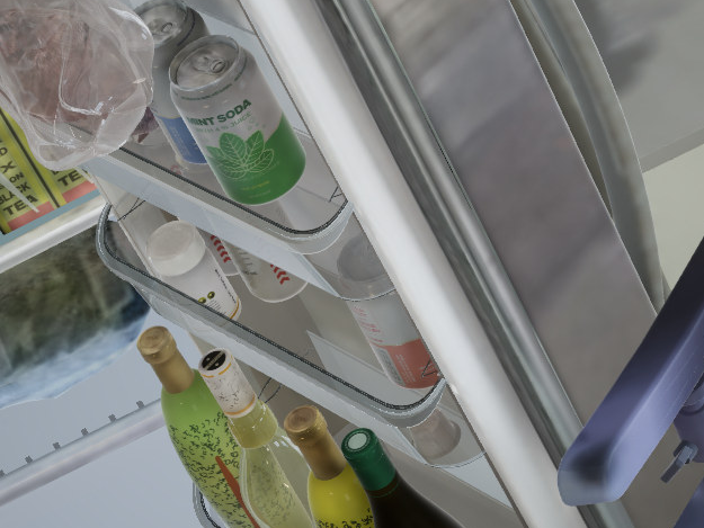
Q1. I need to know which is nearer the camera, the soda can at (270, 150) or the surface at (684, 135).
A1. soda can at (270, 150)

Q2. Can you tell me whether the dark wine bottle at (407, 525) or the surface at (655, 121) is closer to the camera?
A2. dark wine bottle at (407, 525)

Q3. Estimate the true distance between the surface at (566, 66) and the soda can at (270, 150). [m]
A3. 0.22

